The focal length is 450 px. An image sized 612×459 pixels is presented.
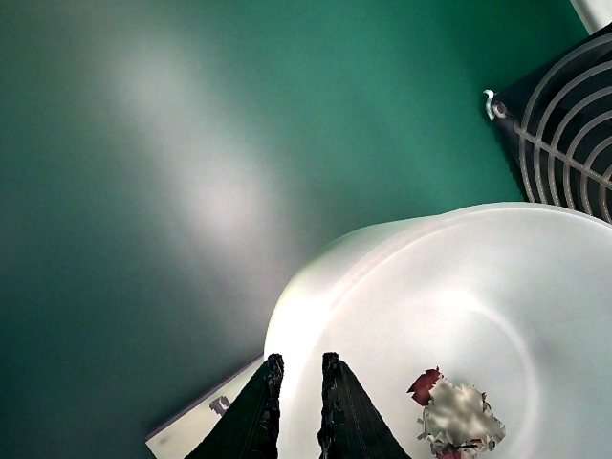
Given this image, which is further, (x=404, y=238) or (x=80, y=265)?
(x=80, y=265)

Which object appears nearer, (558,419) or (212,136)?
(558,419)

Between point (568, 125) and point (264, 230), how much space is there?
0.131 metres

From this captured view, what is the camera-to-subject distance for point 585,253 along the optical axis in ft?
0.295

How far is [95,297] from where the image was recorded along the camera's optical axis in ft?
0.568

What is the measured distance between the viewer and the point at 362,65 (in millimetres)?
188

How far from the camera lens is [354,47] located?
7.38 inches

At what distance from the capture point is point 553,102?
0.493 ft

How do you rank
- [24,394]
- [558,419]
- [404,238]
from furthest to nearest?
[24,394] > [558,419] > [404,238]

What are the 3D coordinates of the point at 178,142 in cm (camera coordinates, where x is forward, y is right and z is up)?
(17.8, -5.1, 3.5)

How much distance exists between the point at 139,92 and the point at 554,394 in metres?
0.172

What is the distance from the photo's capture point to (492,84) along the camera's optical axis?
194mm

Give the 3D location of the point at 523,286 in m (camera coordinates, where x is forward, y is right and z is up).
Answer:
(0.104, 0.051, -0.013)

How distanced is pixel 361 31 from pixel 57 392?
0.189 metres

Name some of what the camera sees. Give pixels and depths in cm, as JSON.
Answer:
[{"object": "crumpled scraps", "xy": [450, 409], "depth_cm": 10.0}]

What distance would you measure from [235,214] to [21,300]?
0.087m

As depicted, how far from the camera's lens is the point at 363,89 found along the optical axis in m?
0.188

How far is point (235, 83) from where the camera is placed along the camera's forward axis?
0.181 m
